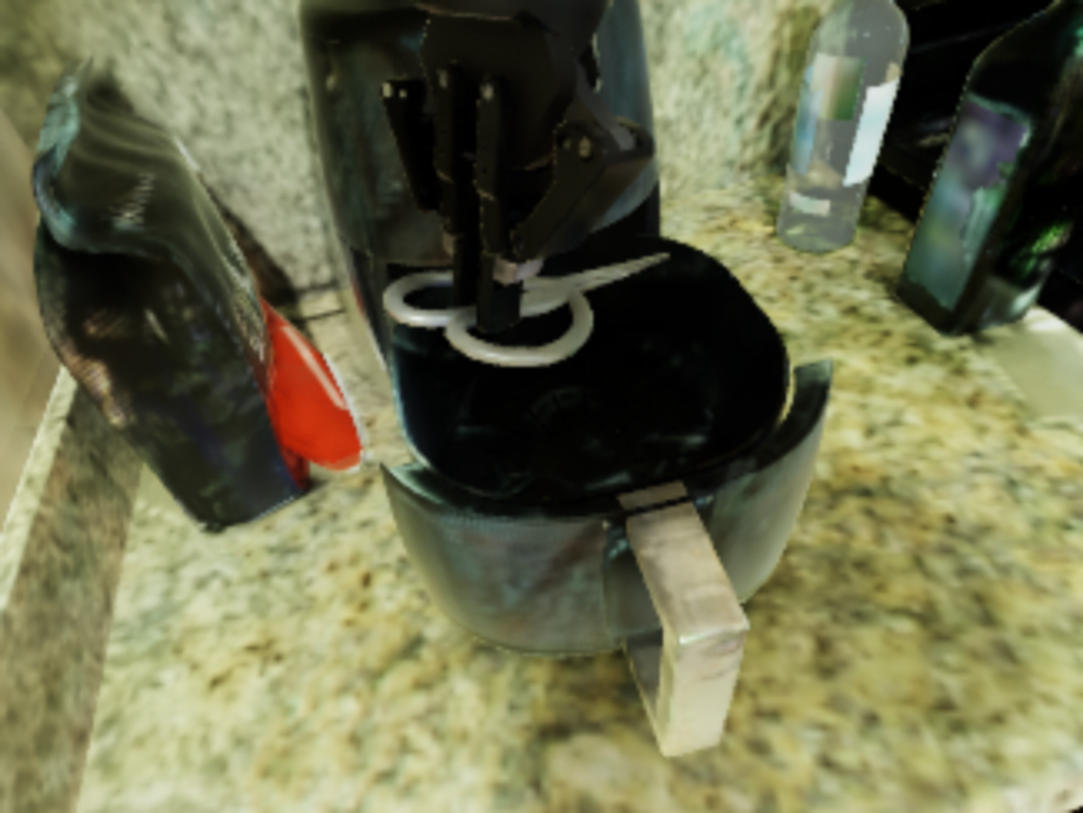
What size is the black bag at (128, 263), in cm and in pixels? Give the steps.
True size: about 32.9 cm
Opposite edges: (48, 103), (256, 519)
Apparent size = sqrt((256 - 48)^2 + (519 - 103)^2) = 465 px
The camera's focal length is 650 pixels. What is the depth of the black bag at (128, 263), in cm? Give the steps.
Depth = focal length * true size / apparent size = 650 * 32.9 / 465 = 46.0 cm
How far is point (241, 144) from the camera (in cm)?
62.9
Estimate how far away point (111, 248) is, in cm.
37.8
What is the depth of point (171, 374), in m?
0.468
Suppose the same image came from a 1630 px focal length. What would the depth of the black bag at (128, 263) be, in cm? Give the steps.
Depth = focal length * true size / apparent size = 1630 * 32.9 / 465 = 115.3 cm
